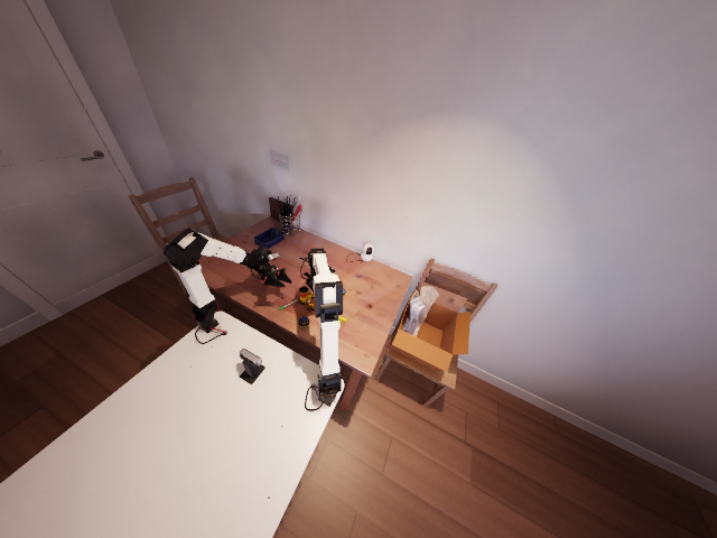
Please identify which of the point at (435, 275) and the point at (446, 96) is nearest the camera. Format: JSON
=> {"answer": "point at (446, 96)"}
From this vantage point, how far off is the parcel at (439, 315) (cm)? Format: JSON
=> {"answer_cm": 146.0}
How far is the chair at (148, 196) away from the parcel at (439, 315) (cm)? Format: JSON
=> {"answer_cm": 204.2}
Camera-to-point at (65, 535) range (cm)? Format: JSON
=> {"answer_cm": 52.1}
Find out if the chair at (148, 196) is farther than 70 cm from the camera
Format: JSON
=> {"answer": true}
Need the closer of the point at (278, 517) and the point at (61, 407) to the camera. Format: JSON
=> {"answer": "point at (278, 517)"}
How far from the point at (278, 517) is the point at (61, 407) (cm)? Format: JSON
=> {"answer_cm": 162.7}
